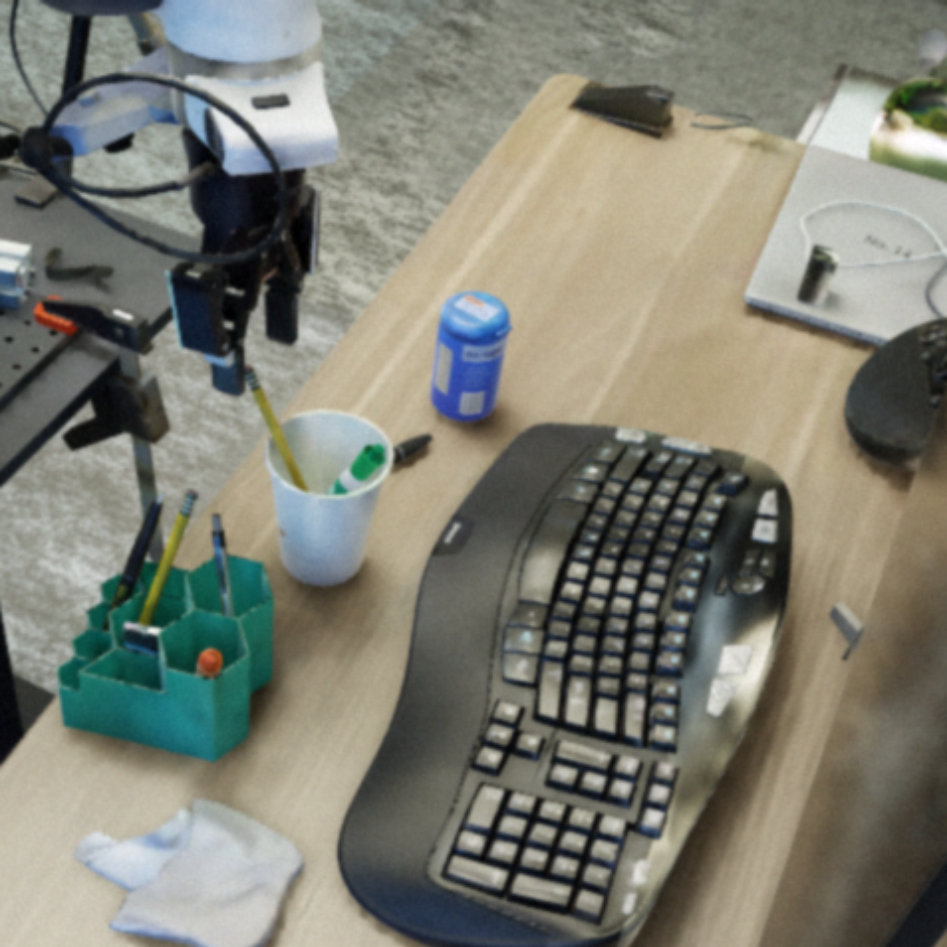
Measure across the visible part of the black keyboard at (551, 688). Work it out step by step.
Physical size: about 23.2 cm
Edge pixels: (411, 644), (736, 748)
Apparent size = sqrt((736 - 411)^2 + (748 - 644)^2) = 341 px
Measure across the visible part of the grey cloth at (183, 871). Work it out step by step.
Physical size: about 13.5 cm
Edge pixels: (79, 842), (283, 899)
Apparent size = sqrt((283 - 79)^2 + (899 - 842)^2) = 212 px
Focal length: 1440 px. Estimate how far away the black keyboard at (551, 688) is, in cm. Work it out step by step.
Distance from the camera = focal length * physical size / apparent size = 1440 * 23.2 / 341 = 98.0 cm
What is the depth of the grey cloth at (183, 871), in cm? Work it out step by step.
Distance from the camera = focal length * physical size / apparent size = 1440 * 13.5 / 212 = 91.7 cm
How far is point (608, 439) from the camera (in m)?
1.148
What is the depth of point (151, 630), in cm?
91.2
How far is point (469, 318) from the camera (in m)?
1.128
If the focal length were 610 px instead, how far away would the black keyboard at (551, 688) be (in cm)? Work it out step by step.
Distance from the camera = focal length * physical size / apparent size = 610 * 23.2 / 341 = 41.5 cm
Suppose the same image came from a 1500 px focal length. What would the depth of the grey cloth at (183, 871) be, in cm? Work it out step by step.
Distance from the camera = focal length * physical size / apparent size = 1500 * 13.5 / 212 = 95.5 cm
